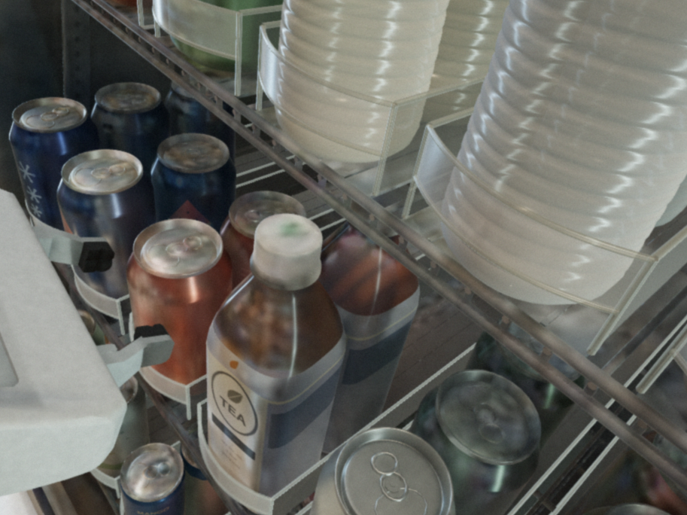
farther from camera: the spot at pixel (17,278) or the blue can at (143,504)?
the blue can at (143,504)
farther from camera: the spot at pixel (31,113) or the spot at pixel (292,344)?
the spot at pixel (31,113)
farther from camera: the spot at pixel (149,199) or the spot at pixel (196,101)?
the spot at pixel (196,101)
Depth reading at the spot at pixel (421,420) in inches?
11.6 in
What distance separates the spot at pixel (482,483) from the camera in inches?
10.7 in
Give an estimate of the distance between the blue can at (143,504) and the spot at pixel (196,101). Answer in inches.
13.5 in
